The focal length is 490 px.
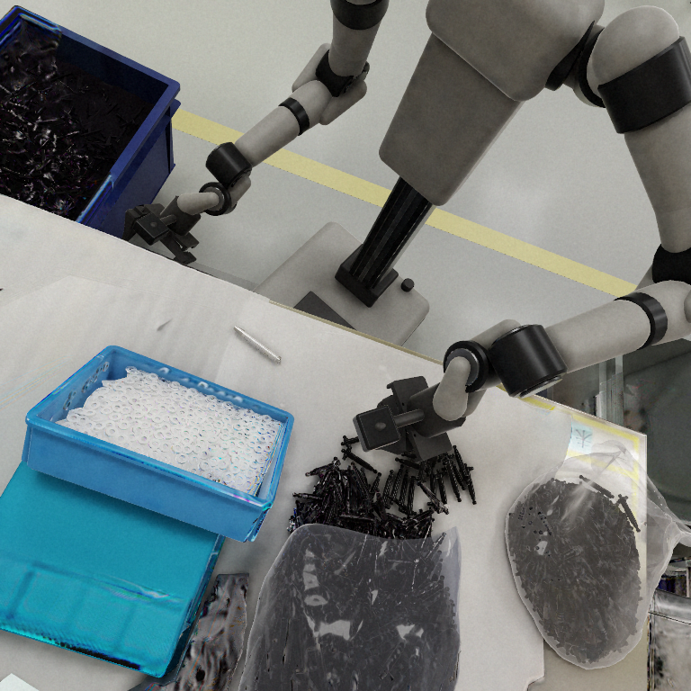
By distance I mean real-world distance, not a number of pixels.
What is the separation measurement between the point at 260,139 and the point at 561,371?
65.3 cm

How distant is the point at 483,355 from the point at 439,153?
477 mm

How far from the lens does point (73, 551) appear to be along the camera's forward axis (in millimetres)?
498

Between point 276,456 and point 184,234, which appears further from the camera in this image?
point 184,234

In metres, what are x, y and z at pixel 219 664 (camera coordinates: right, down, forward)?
(-0.137, 0.349, 0.532)

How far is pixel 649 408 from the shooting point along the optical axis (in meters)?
1.685

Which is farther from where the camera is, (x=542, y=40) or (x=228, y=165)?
(x=228, y=165)

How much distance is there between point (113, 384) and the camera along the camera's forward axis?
22.22 inches

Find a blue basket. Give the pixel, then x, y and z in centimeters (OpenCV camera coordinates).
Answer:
(232,520), at (-11.4, 17.7, 49.1)

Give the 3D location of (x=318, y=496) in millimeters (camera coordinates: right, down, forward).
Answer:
(-36, 196, 632)

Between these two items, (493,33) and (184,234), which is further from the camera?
(184,234)

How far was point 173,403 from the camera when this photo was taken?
0.575 metres

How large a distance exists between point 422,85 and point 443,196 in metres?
0.201

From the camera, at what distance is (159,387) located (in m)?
0.590

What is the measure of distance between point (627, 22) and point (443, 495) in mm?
595

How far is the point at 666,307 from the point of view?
21.13 inches

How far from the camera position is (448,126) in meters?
0.797

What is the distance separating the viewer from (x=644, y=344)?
545 millimetres
